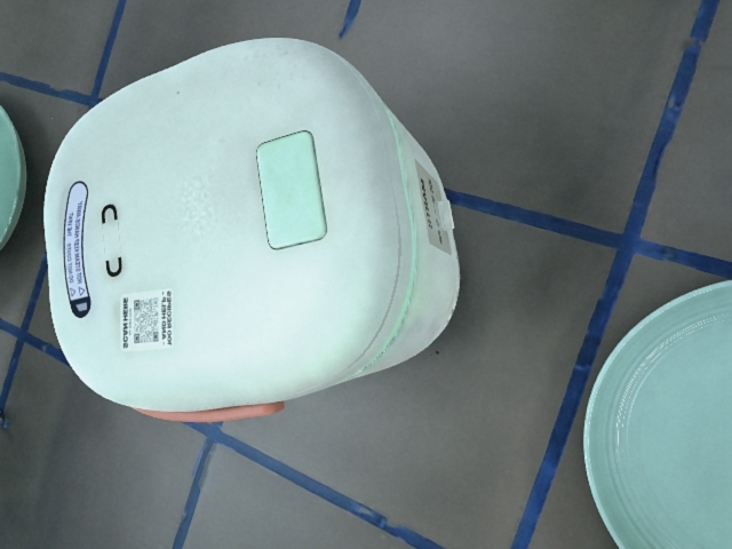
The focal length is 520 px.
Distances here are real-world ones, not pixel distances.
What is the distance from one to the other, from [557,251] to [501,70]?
13.5cm

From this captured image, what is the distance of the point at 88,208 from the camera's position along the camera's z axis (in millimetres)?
246

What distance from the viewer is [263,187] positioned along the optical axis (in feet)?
0.70

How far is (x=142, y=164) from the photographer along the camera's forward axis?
23.6 centimetres

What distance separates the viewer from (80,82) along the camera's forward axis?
51.4 centimetres

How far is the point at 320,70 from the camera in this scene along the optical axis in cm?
21.4

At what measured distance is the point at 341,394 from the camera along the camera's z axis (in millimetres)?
396

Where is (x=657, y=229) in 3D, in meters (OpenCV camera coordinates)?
(0.183, -0.028, 0.330)

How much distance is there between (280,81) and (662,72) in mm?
260

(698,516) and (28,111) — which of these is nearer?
(698,516)

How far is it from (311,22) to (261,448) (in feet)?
1.14

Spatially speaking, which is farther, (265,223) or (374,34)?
(374,34)

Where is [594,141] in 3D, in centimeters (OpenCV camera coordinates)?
(15.1, -8.8, 34.7)

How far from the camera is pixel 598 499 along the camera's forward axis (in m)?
0.31

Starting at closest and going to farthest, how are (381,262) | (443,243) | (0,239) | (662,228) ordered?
1. (381,262)
2. (443,243)
3. (662,228)
4. (0,239)

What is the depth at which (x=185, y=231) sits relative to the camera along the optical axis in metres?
0.23

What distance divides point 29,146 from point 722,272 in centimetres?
61.2
